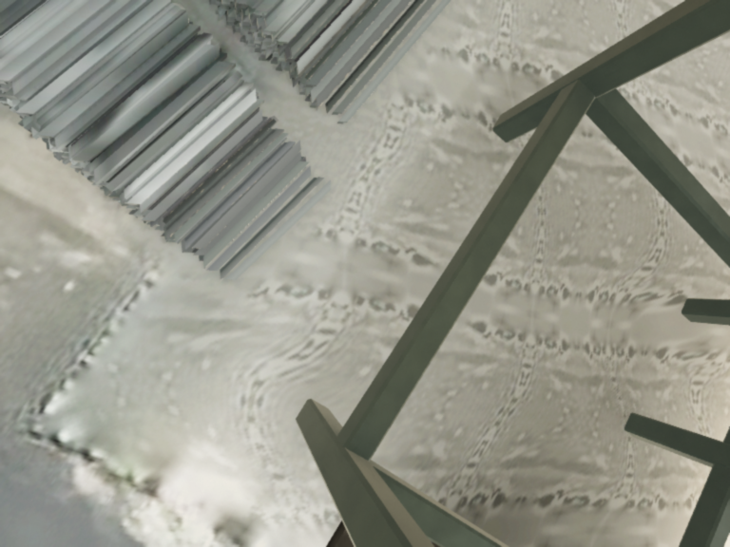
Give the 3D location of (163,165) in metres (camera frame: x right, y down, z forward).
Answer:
(-0.276, -0.147, 0.556)

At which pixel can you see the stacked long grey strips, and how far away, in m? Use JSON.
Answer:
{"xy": [370, 34], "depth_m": 0.713}

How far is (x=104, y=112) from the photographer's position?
1.678 ft

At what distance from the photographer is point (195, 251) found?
622 millimetres

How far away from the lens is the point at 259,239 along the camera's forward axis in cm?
65.6

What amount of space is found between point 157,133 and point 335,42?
1.089 feet

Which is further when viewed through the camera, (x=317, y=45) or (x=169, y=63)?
(x=317, y=45)

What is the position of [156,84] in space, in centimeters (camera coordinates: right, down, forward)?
(-26.9, -24.5, 52.5)

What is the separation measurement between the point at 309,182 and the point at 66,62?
13.64 inches

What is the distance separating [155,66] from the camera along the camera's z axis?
0.527 meters

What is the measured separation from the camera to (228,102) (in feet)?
1.899

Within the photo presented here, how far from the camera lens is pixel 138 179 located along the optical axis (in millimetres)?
541

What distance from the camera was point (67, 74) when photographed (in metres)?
0.484

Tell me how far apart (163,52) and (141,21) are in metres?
0.040

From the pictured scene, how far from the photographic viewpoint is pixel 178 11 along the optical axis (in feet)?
1.723

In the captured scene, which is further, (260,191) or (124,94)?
(260,191)

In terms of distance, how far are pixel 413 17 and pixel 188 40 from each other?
414 millimetres
